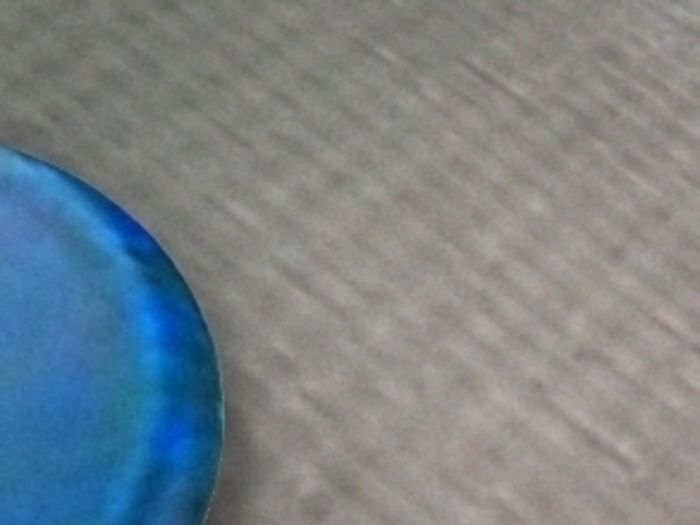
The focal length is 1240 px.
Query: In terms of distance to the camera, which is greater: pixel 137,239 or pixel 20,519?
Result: Pixel 137,239, by depth.
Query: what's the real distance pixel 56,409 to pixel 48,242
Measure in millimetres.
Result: It's about 32 millimetres.
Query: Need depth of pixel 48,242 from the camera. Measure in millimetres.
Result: Around 206 millimetres.
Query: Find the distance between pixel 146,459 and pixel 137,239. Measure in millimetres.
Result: Roughly 42 millimetres in a straight line.
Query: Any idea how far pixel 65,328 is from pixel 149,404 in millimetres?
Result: ~19 millimetres
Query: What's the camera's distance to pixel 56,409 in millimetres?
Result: I'd estimate 188 millimetres.
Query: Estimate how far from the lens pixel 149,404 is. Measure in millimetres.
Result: I'd say 192 millimetres.
